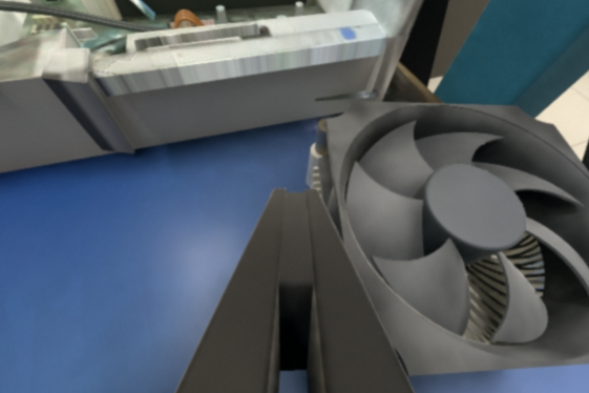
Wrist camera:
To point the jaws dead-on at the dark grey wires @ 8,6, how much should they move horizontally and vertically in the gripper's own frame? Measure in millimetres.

left by 128 / up by 73

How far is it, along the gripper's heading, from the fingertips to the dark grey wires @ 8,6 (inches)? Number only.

3

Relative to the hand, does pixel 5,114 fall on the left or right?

left

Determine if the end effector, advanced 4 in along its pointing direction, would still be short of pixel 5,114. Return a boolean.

False

